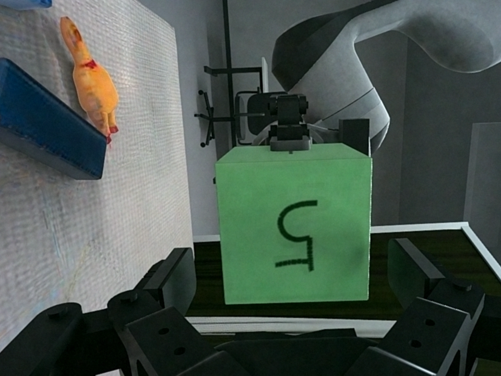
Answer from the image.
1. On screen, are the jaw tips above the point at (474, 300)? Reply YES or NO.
YES.
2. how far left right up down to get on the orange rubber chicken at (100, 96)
Left by 8.9 in, up by 3.2 in.
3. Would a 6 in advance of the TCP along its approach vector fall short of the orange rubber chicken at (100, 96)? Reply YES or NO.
YES.
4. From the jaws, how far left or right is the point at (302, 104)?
Right by 0.4 in.
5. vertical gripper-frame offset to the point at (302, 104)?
Up by 2.7 in.
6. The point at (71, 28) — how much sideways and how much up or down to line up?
Left by 9.3 in, up by 6.0 in.
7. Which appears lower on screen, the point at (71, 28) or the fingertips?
The fingertips.
